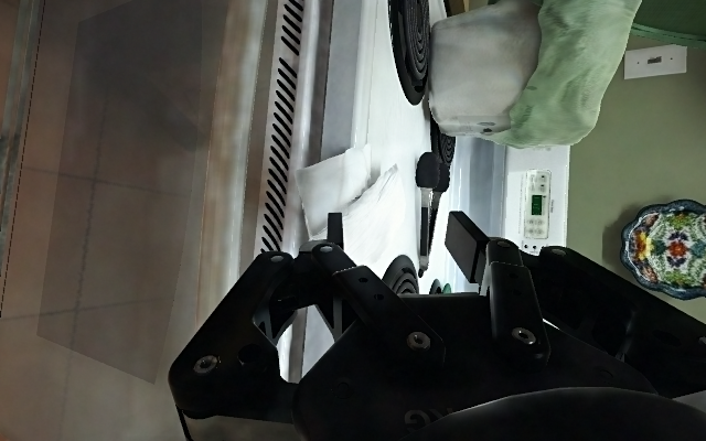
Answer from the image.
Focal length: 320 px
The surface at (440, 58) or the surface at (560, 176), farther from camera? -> The surface at (560, 176).
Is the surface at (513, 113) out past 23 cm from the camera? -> Yes.
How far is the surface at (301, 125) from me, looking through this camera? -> Approx. 27.9 cm.
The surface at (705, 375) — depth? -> Approx. 7.5 cm.
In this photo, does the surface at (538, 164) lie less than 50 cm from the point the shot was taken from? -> No.
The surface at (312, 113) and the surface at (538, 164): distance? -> Approx. 60.0 cm.
